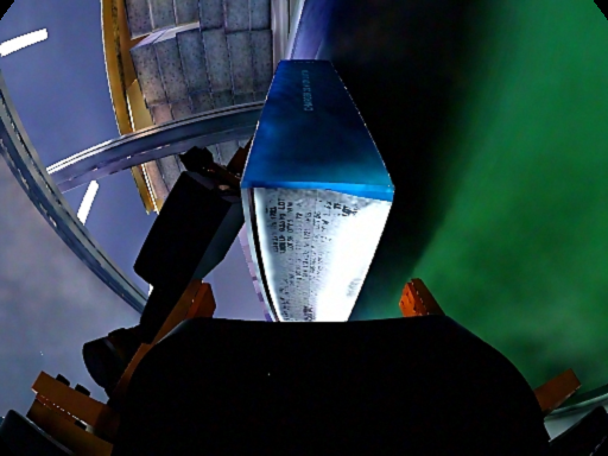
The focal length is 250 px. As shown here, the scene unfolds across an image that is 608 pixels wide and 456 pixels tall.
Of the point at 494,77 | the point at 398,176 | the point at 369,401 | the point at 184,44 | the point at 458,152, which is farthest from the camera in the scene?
the point at 184,44

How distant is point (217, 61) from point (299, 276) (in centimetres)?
38.0

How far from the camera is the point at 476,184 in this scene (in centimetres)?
8.7

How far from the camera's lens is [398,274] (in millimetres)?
167

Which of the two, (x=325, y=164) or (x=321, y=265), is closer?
(x=325, y=164)

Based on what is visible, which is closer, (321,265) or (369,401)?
(369,401)

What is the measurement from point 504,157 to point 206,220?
167 millimetres

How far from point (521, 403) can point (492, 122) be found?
0.319 ft

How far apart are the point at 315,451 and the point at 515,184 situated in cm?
9.7

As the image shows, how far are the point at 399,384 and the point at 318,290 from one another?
88 mm

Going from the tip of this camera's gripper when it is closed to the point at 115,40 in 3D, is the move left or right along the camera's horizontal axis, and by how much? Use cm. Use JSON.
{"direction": "left", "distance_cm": 26.6}

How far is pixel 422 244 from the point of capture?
0.439ft

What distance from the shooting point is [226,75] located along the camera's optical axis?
0.346 metres

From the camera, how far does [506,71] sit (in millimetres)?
55

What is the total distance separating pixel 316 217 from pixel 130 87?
0.410m

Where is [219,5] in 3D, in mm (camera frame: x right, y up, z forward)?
(-125, 327, 256)

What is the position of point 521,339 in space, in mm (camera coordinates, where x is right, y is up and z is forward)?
(90, -46, 70)

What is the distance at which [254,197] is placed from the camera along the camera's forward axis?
73 millimetres

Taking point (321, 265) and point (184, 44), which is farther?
point (184, 44)

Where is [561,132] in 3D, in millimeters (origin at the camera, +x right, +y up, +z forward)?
(78, 29, 44)

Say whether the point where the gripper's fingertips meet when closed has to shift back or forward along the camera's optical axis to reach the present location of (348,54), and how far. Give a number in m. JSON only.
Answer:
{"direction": "forward", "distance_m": 0.060}

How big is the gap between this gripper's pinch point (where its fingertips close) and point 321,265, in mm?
13

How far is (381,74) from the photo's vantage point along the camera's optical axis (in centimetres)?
12.5

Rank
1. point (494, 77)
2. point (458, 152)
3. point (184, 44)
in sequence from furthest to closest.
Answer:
point (184, 44) → point (458, 152) → point (494, 77)

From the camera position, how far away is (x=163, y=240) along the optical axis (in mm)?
161

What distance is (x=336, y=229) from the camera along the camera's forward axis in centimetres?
7.7

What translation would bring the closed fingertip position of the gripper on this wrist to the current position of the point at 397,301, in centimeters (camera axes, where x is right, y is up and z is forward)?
(6.8, -2.9, 8.4)
